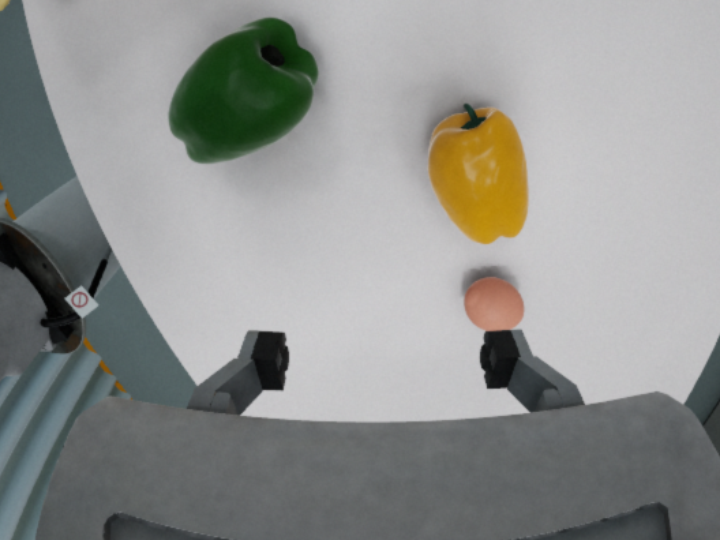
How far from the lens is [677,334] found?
0.43 metres

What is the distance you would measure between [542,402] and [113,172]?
38.1cm

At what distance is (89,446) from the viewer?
8.7 cm

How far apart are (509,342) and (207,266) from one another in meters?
0.31

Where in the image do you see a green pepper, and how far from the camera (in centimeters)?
[236, 117], 20.2 centimeters

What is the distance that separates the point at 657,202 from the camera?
0.32 meters

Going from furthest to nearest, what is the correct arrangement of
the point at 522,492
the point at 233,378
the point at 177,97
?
the point at 177,97 > the point at 233,378 > the point at 522,492

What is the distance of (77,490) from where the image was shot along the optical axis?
2.94 inches

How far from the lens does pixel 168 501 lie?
7.8 centimetres

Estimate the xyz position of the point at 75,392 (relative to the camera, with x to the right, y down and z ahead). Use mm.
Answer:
(-1302, 577, 1395)

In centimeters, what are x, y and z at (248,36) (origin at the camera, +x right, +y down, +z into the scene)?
(-6.4, -13.0, 18.4)

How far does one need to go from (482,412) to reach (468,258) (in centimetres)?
26.5

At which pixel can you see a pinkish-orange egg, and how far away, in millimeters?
(499, 303), 330 millimeters

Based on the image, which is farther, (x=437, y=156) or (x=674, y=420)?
(x=437, y=156)

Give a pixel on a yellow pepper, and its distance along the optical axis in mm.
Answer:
(492,180), 237 mm

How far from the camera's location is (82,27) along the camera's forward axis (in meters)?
0.23

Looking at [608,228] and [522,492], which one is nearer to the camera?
[522,492]

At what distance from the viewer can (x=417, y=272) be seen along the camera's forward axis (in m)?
0.37

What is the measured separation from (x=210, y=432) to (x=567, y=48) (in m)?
0.34

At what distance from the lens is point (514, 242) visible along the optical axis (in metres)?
0.35
